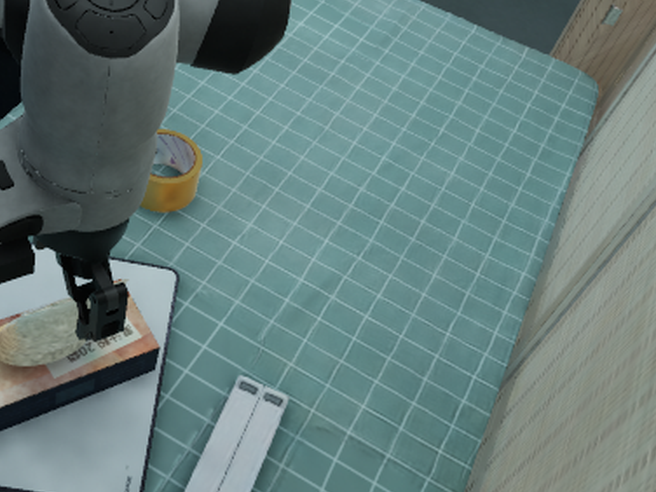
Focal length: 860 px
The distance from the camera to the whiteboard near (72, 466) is 81.8 centimetres.
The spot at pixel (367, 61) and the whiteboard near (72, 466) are 80.7 centimetres apart.
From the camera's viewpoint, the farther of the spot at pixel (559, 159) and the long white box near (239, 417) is the spot at pixel (559, 159).
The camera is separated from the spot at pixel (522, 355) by 107.6 centimetres.
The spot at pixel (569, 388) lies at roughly 82.3 centimetres from the camera.
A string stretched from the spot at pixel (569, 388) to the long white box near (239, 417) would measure 32.6 centimetres.
